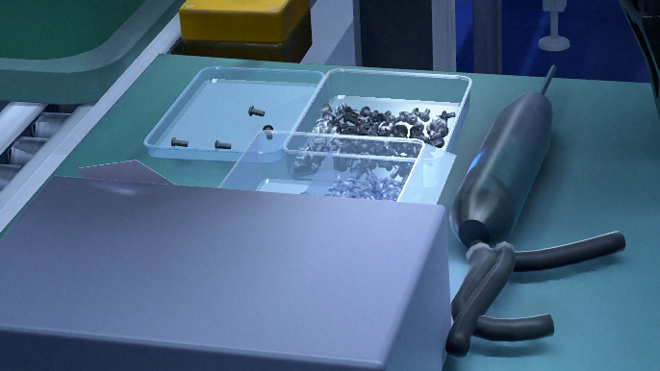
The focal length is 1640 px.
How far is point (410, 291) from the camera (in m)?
0.675
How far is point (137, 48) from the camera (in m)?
1.132
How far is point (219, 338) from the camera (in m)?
0.647
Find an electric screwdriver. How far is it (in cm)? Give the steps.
Pixel: (529, 135)
Edges: (482, 143), (539, 168)
Size in the image = √((539 − 482)² + (168 − 143)²) = 62 px
Actual size ≈ 3.5 cm
Depth = focal length × actual size / size in the image = 1640 × 3.5 / 62 = 92.6 cm
